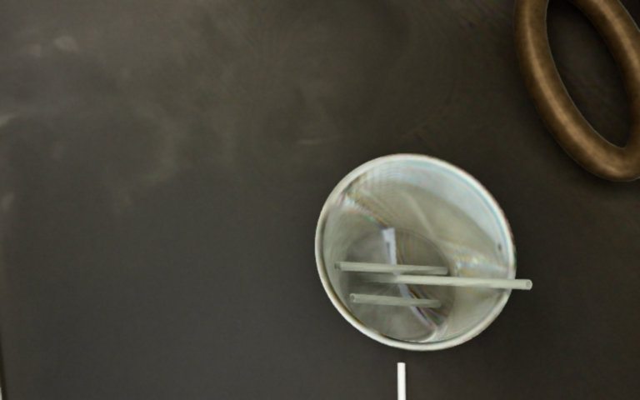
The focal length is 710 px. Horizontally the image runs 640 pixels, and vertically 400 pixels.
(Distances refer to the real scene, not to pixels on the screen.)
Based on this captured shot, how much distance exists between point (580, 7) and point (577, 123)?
0.171 ft

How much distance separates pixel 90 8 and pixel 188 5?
0.037 m

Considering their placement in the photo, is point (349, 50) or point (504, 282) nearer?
point (504, 282)

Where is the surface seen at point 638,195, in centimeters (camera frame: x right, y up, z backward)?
(10.9, 0.2, -24.1)

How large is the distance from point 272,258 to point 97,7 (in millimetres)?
118

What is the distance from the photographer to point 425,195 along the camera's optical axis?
0.209m

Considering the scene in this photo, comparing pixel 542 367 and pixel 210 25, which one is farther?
pixel 210 25

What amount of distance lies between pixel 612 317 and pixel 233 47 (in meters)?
0.160

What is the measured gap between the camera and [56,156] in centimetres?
24.7

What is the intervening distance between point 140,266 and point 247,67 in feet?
0.266

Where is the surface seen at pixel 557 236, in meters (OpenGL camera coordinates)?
(0.079, -0.012, -0.237)

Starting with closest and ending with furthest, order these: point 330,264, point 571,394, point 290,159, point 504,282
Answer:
point 504,282, point 330,264, point 571,394, point 290,159

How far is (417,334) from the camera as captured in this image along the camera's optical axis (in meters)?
0.222

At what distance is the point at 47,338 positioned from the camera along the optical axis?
22.7 cm

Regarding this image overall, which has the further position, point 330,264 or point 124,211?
point 124,211

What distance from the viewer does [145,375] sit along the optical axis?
0.223m

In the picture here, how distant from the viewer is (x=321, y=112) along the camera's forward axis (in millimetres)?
252

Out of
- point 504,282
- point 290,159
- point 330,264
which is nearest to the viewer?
point 504,282

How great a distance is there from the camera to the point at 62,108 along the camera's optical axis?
25.3 cm

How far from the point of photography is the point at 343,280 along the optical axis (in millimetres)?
228

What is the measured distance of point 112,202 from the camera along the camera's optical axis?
241 mm

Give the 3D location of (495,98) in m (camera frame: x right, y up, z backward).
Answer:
(0.063, 0.036, -0.253)

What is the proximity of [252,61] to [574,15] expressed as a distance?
0.121 metres
